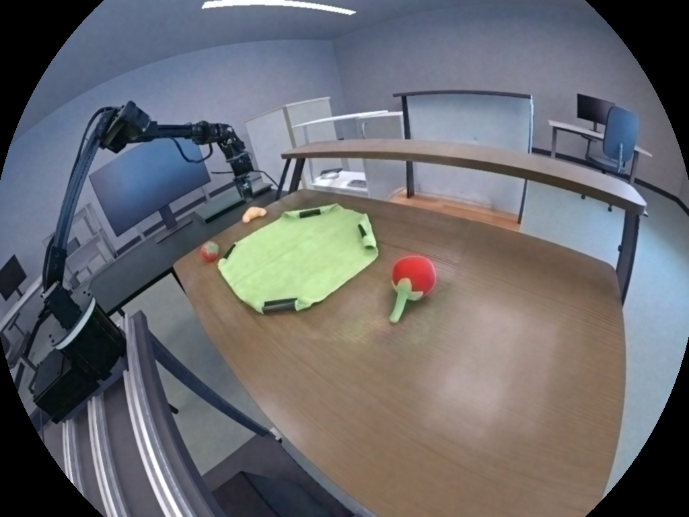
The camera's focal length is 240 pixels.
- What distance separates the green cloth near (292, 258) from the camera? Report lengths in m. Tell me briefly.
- 0.405 meters.
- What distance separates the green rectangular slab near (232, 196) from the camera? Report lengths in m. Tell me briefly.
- 1.065 meters.
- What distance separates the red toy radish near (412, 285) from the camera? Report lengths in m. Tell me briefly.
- 0.256 meters.
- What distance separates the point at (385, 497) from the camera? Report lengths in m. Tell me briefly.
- 0.119 meters.
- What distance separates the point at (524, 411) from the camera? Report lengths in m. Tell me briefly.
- 0.143 meters.
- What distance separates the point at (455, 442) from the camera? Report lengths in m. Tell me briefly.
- 0.144 meters.
